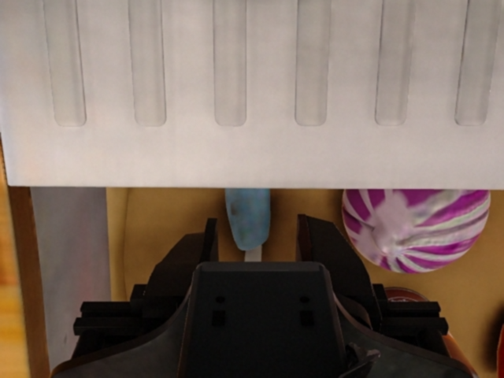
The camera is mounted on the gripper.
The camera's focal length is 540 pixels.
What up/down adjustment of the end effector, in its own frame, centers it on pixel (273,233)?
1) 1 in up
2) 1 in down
2
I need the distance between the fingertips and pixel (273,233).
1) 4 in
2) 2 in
2
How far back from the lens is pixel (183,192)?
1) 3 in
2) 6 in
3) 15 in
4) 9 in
4
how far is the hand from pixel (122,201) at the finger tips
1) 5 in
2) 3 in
2
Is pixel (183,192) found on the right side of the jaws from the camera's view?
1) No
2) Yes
1
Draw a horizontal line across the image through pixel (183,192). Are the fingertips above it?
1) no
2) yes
1
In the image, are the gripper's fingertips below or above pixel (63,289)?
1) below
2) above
2
